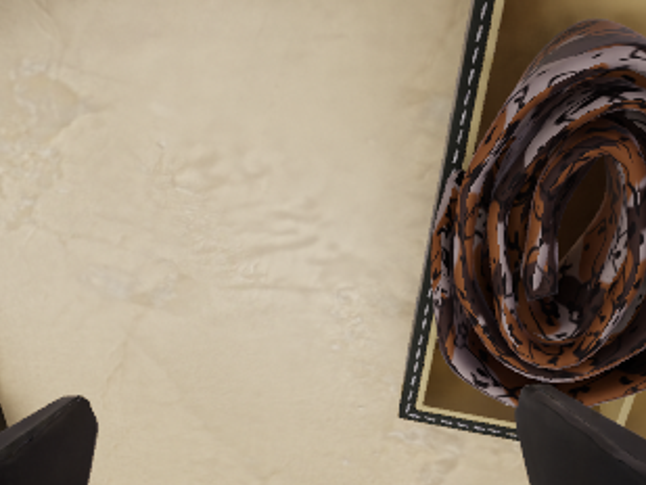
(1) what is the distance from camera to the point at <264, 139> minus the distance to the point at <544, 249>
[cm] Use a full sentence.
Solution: Seen from the camera, the point at <264, 139> lies further off than the point at <544, 249> by about 8.6 cm.
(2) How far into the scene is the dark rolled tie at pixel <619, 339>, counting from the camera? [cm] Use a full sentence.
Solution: From where the picture was taken, the dark rolled tie at pixel <619, 339> is about 19.9 cm away.
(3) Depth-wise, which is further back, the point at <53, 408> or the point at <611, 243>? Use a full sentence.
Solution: Ranking the point at <53, 408> and the point at <611, 243> by depth, the farther comes out as the point at <611, 243>.
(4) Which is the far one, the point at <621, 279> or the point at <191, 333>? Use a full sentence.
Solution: Given the point at <621, 279> and the point at <191, 333>, the farther one from the lens is the point at <191, 333>.
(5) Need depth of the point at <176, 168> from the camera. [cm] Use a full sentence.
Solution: The point at <176, 168> lies at roughly 28.7 cm from the camera.
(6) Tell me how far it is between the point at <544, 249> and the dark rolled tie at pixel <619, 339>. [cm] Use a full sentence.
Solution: The vector from the point at <544, 249> to the dark rolled tie at pixel <619, 339> has a length of 3.6 cm.
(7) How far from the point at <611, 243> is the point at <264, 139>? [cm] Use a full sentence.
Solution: The vector from the point at <264, 139> to the point at <611, 243> has a length of 13.2 cm.
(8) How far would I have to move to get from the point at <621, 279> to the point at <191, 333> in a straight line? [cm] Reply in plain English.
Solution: Straight-line distance, the point at <621, 279> to the point at <191, 333>: 18.7 cm.
